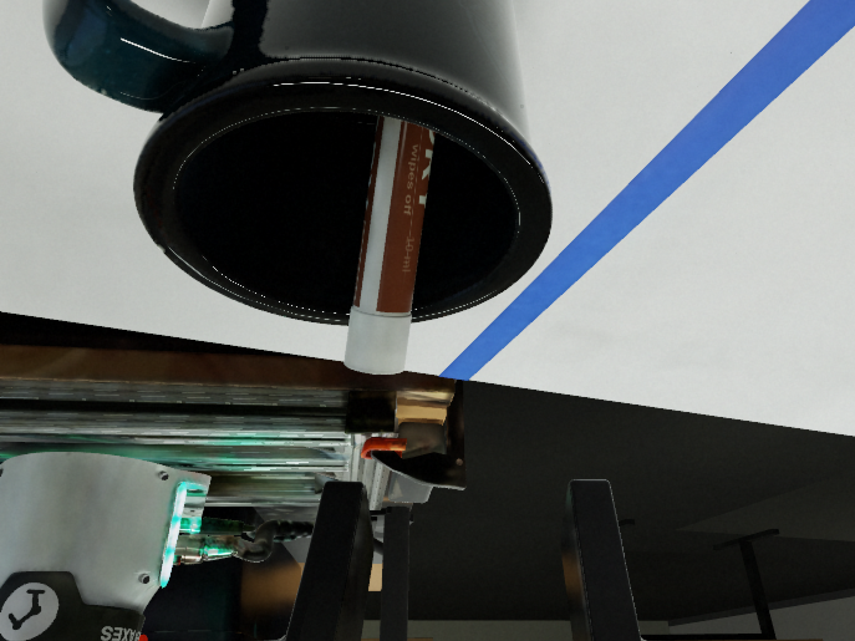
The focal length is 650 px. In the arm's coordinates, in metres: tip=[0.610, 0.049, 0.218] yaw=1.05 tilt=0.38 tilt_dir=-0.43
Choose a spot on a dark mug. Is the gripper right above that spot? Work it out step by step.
Dark mug: pixel (366, 32)
Where the gripper would land: (454, 20)
Gap right in the image ≈ -0.018 m
Gap up in the image ≈ 0.040 m
Image right, in the arm's axes = (cos(yaw), sin(yaw)) = (cos(1.05), sin(1.05)) = (0.498, 0.867)
Image up, in the arm's axes = (-sin(yaw), cos(yaw)) = (-0.867, 0.498)
Move = gap right × image right + gap up × image up = -0.018 × (0.498, 0.867) + 0.040 × (-0.867, 0.498) = (-0.044, 0.004) m
New position = tip + move = (0.610, 0.049) + (-0.044, 0.004) = (0.566, 0.053) m
Length of the move = √((-0.044)² + 0.004²) = 0.044 m
Lined up (within 0.02 m)? 0.044 ≥ 0.02, so no
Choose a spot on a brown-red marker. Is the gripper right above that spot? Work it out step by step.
Brown-red marker: pixel (411, 149)
Where the gripper would land: (454, 20)
Gap right in the image ≈ -0.014 m
Gap up in the image ≈ -0.007 m
Image right, in the arm's axes = (cos(yaw), sin(yaw)) = (cos(1.05), sin(1.05)) = (0.498, 0.867)
Image up, in the arm's axes = (-sin(yaw), cos(yaw)) = (-0.867, 0.498)
Move = gap right × image right + gap up × image up = -0.014 × (0.498, 0.867) + (-0.007) × (-0.867, 0.498) = (-0.001, -0.016) m
New position = tip + move = (0.610, 0.049) + (-0.001, -0.016) = (0.609, 0.033) m
Length of the move = √((-0.001)² + (-0.016)²) = 0.016 m
Lined up (within 0.02 m)? 0.016 < 0.02, so yes
